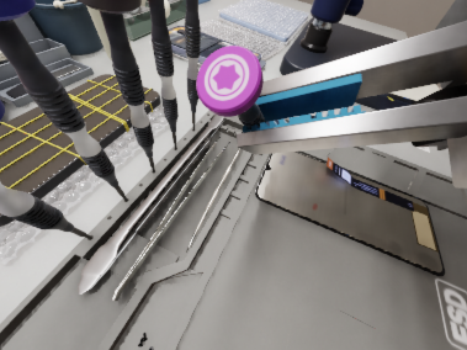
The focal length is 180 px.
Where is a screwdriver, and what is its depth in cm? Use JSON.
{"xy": [9, 201], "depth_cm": 6.2}
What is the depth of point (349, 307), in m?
0.121
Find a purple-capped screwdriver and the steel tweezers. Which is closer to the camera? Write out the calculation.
Purple-capped screwdriver: pixel (217, 86), depth ≈ 5.1 cm
Steel tweezers: pixel (122, 284), depth ≈ 10.3 cm
Comparison: 5.1 < 10.3
Closer: purple-capped screwdriver
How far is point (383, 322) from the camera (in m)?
0.119
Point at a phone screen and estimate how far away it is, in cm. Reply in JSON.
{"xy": [372, 205], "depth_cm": 16.8}
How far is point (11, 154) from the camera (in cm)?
13.0
